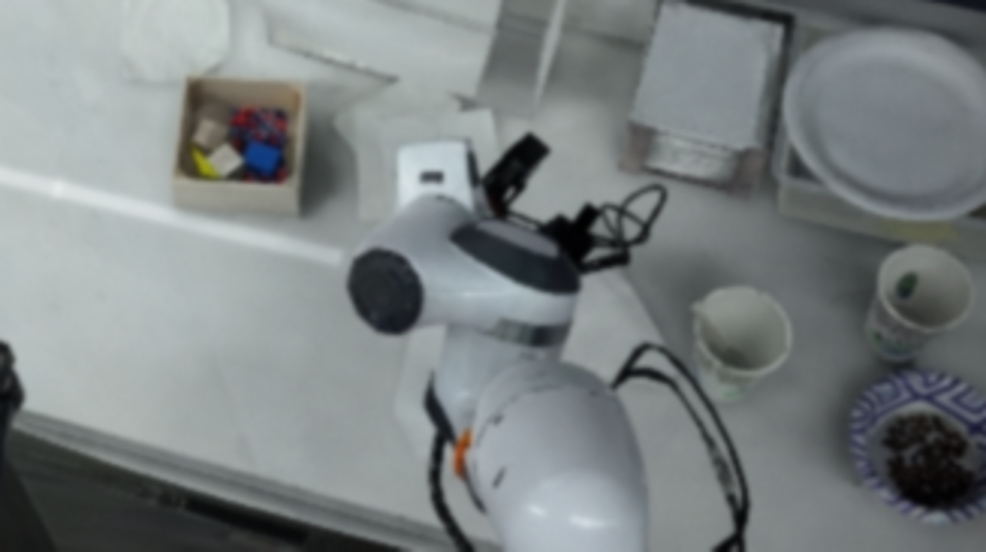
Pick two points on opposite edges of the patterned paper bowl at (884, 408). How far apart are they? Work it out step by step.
True size ~ 14.7 cm
Opposite edges: (931, 371), (931, 521)
Apparent size = 521 - 371 = 150 px
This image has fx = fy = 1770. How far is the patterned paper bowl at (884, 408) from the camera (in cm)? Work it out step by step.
Distance = focal length * true size / apparent size = 1770 * 14.7 / 150 = 173.5 cm
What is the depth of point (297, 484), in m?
1.722
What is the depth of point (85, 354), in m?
1.800
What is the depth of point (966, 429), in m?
1.706
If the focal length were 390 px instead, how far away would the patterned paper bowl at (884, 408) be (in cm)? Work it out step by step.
Distance = focal length * true size / apparent size = 390 * 14.7 / 150 = 38.2 cm
